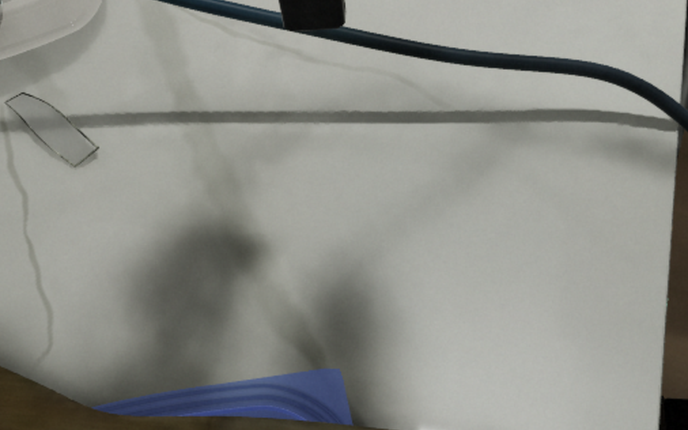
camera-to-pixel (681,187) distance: 69 in
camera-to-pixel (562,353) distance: 20 in
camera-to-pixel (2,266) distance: 21 in
